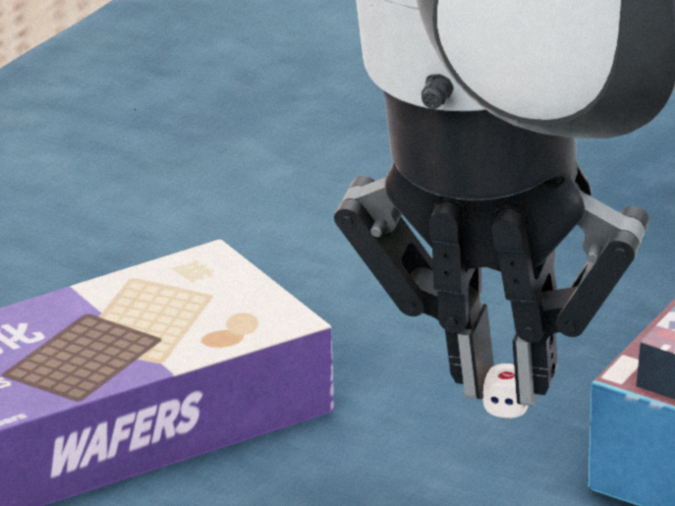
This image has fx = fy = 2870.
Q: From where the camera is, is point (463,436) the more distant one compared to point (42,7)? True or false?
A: false
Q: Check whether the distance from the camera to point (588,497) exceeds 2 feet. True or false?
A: true
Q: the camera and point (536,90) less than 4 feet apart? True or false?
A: true
